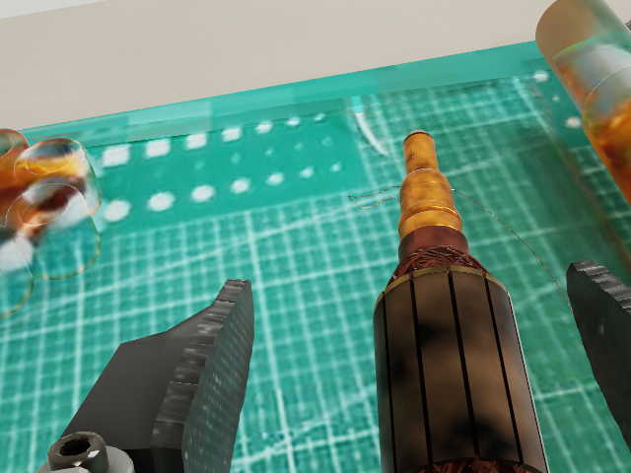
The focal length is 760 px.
### Distance from camera: which is greater, the spot at 91,469 or the rotor seen at 460,359?
The rotor seen at 460,359.

### Depth of the spot at 499,323 from the viewer? I need it in metres.
0.158 metres.

### What's the camera depth reading for the spot at 140,133? I need it in metres.
0.265 metres.

